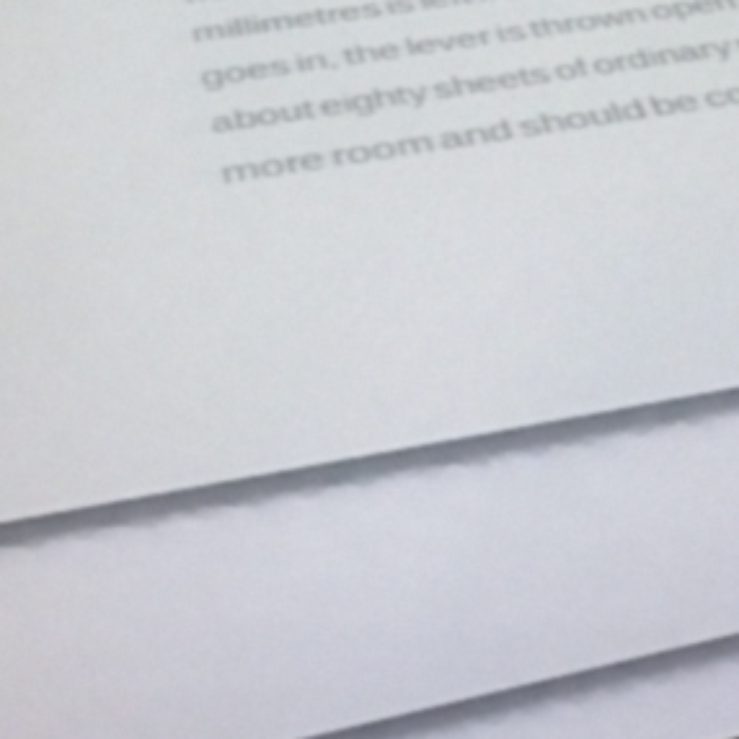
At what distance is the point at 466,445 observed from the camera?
0.411ft

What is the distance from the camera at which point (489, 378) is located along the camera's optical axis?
12.6cm

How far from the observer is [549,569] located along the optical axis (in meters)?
0.118

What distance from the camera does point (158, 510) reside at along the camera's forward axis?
4.83 inches

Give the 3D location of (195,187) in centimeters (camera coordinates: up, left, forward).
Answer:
(1.5, 1.4, 14.1)

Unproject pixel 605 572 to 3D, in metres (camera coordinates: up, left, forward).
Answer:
(-0.014, -0.016, 0.117)

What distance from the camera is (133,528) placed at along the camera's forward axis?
0.399 feet

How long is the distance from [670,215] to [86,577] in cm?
5.4

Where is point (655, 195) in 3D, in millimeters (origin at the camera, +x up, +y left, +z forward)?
(14, -23, 139)

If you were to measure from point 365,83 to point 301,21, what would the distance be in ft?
0.036

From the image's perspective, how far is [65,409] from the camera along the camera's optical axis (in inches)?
4.96

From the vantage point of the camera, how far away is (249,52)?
6.02 inches

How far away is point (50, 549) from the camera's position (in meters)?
0.121

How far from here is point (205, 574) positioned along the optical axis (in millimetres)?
119
